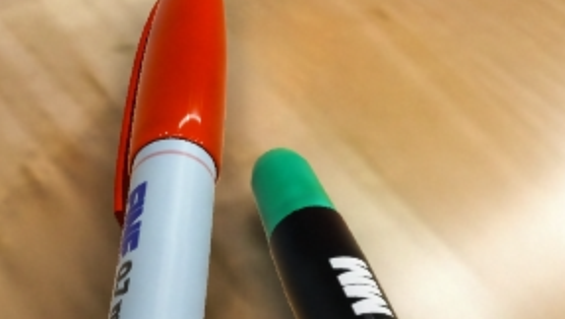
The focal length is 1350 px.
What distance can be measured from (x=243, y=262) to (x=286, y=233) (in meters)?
0.012

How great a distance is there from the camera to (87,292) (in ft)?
0.540

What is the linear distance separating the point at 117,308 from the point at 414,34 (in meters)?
0.085

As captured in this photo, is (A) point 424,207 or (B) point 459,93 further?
(B) point 459,93

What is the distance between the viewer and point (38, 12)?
8.48 inches

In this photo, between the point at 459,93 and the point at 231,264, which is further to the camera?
the point at 459,93

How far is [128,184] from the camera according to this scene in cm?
17.4

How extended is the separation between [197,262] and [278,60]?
0.059 meters

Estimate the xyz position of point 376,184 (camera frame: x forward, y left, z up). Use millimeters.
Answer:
(184, -13, -3)

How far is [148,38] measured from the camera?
7.63 inches

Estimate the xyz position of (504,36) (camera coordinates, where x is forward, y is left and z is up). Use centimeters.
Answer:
(21.6, -3.6, 2.0)

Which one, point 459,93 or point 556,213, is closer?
point 556,213

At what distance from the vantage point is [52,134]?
190 millimetres

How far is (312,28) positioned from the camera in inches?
8.48

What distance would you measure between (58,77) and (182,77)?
29 millimetres

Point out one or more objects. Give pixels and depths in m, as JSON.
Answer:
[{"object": "black pen", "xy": [300, 213], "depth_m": 0.161}]

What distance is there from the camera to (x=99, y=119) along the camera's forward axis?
0.634ft

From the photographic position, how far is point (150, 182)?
164 millimetres
